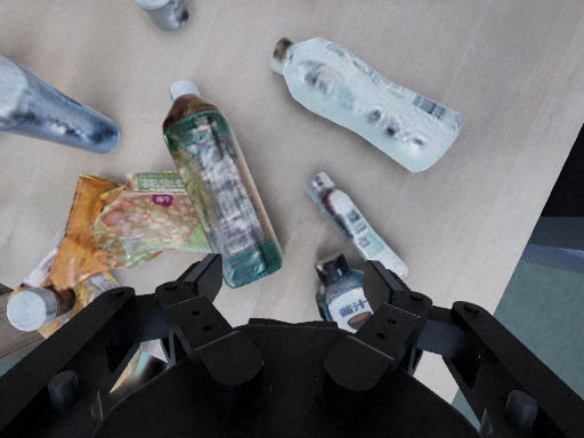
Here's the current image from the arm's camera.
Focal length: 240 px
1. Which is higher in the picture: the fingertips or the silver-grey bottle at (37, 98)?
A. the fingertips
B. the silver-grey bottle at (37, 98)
B
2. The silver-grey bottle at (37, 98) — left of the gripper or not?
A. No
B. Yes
B
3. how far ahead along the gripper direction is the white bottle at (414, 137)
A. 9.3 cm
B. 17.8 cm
A
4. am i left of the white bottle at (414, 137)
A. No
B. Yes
B
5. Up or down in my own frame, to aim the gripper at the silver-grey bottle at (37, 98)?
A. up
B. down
A
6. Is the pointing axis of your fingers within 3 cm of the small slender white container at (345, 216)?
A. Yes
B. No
B
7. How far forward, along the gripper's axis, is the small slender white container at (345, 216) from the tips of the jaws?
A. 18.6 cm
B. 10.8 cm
B
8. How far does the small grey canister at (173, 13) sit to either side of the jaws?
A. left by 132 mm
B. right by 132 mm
A
